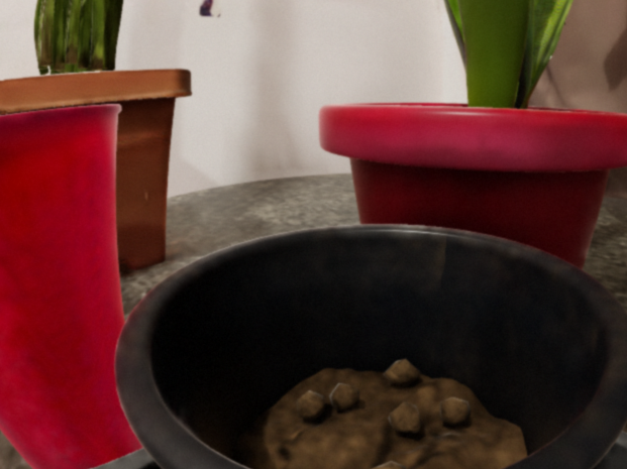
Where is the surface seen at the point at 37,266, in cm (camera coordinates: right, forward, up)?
(-7.2, 9.0, -1.0)

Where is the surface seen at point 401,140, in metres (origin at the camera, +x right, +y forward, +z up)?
(0.026, 0.116, 0.028)

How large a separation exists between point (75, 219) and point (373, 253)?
0.277 ft

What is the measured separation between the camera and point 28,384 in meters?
0.095

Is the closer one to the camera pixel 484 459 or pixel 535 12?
pixel 484 459

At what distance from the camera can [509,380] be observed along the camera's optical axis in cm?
9.5

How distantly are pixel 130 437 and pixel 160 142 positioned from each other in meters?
0.223

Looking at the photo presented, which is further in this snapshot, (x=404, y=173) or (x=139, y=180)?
(x=139, y=180)

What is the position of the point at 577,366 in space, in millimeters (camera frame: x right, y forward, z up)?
(48, 63, -27)

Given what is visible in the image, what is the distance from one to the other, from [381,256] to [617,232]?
34.9 centimetres

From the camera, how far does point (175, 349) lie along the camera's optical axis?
8.0 centimetres

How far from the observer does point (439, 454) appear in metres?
0.085

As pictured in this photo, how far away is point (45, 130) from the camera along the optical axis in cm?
8.3

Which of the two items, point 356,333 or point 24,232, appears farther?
point 356,333

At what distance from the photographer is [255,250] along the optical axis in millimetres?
107

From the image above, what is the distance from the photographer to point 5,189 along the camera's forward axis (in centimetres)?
7.8

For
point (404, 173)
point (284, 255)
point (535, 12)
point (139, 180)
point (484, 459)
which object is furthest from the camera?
point (139, 180)

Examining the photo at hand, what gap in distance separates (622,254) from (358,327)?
29.1 centimetres

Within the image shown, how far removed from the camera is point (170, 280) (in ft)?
0.284

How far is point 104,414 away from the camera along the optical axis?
117mm

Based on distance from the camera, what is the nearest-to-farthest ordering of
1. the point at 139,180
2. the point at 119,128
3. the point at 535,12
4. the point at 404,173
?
the point at 404,173 → the point at 535,12 → the point at 119,128 → the point at 139,180

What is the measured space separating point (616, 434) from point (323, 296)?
8.8 cm

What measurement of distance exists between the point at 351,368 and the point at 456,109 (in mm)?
85
